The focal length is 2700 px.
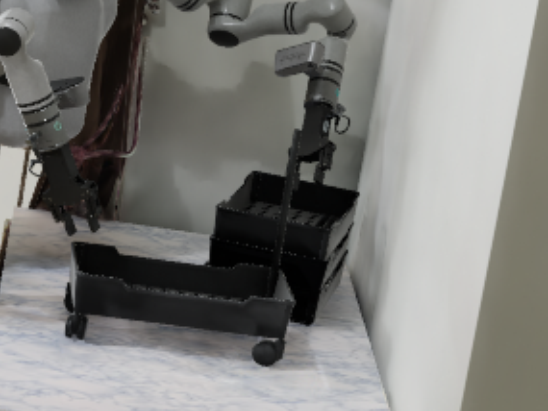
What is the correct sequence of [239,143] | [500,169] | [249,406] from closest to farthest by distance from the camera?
[500,169] < [249,406] < [239,143]

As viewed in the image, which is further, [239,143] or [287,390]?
[239,143]

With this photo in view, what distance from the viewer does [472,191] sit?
3742 mm

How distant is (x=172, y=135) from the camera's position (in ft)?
16.452

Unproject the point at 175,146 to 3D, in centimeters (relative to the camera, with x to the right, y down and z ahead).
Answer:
(-18.2, -10.9, 502.0)

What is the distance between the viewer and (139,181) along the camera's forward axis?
5031 millimetres

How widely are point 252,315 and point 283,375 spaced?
0.104m

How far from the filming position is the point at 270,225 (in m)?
4.481

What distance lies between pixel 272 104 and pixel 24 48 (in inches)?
40.47

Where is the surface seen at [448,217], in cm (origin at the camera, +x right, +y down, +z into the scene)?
(25.4, 1.8, 391.2)

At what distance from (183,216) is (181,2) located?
51.1 centimetres

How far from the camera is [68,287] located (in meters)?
4.348

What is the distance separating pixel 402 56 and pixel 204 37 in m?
0.449

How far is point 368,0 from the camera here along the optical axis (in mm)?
4982

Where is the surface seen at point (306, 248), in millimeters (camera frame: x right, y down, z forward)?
(54, 72, 4479)

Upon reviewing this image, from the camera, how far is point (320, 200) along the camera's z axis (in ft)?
15.751

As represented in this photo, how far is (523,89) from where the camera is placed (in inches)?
136.92

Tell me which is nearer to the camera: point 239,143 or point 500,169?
point 500,169

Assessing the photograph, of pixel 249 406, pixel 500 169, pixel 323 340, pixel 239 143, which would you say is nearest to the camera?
pixel 500 169

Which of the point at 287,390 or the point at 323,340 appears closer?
the point at 287,390

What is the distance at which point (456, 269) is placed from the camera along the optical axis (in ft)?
12.375

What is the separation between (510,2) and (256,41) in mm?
1372

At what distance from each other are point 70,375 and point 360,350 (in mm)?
599
